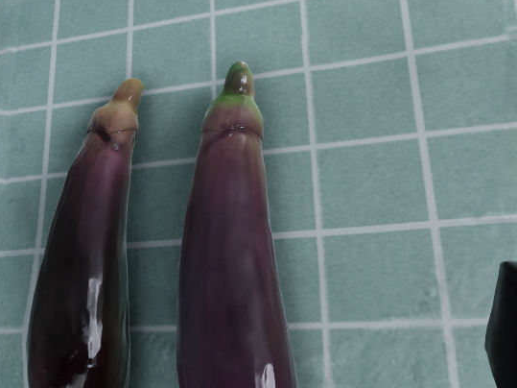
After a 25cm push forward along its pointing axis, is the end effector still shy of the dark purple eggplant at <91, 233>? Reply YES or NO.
NO.
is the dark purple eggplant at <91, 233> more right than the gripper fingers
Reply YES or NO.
NO.
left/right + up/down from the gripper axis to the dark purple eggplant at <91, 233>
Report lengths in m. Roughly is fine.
0.05m left and 0.06m down.
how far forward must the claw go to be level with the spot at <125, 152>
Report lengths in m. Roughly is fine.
About 0.17m.
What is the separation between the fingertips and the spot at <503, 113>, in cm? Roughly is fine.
About 19cm.
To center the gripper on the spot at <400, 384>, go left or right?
Right.
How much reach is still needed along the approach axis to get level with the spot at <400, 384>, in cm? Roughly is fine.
About 8cm.
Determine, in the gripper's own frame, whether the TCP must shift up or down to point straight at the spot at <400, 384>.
Down.
